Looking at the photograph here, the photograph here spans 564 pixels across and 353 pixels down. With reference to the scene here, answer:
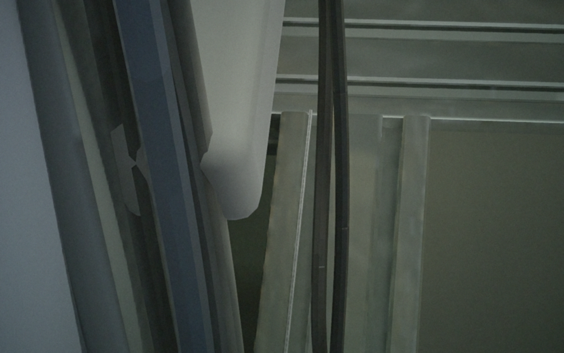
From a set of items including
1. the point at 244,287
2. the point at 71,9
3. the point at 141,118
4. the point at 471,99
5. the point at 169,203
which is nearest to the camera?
the point at 71,9

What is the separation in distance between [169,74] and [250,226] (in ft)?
4.28

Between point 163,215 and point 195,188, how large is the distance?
13 mm

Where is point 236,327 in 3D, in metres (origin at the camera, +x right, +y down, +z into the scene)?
(-0.010, 0.033, 0.396)

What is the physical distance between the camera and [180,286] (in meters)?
0.36

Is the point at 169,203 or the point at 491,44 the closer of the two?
the point at 169,203

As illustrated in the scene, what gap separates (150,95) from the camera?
1.019 feet

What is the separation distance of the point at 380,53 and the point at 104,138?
431 millimetres

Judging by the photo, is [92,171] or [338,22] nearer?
[92,171]

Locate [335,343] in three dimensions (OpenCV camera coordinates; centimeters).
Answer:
(1.4, 4.3, 47.3)

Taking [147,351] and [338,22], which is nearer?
[147,351]

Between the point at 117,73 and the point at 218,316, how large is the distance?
0.251 feet

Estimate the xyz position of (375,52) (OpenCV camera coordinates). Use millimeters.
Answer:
(38, -51, 751)

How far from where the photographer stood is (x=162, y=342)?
1.361ft

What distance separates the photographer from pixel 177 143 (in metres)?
0.33

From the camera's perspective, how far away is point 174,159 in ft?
1.08

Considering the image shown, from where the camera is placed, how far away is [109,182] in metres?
0.34

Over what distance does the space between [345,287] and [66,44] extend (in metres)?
0.18

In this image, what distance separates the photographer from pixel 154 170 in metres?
0.33

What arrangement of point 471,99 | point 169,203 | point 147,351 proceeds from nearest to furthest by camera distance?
point 169,203 < point 147,351 < point 471,99

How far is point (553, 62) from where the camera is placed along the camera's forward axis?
74.1cm

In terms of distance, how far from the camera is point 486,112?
0.73 metres

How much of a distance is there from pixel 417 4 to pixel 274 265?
14.0cm
